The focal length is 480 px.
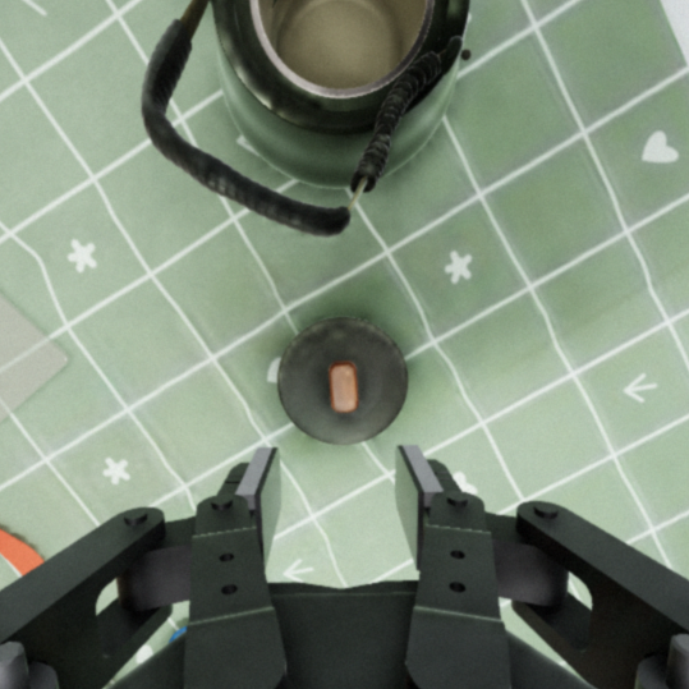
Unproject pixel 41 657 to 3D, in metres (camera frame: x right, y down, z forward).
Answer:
(-0.050, 0.052, 0.074)

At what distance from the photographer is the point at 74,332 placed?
219mm

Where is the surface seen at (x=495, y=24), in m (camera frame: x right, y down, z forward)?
(0.062, -0.131, 0.206)

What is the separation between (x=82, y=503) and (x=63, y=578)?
174 millimetres

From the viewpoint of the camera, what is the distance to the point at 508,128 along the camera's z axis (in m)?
0.212

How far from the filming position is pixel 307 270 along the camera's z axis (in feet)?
0.717

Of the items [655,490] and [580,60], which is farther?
[655,490]

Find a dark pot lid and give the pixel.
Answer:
[317,394]

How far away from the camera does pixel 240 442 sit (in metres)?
0.230

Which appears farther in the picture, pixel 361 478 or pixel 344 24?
pixel 361 478

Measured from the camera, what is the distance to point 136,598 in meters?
0.100

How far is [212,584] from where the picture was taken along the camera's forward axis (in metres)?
0.073

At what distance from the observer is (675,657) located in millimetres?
68

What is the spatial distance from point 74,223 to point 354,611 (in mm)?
208

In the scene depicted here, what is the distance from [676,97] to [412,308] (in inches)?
5.53

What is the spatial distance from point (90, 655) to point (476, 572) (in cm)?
7.2

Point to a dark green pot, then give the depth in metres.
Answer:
[353,146], 0.163 metres

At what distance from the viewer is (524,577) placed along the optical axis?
10.3cm
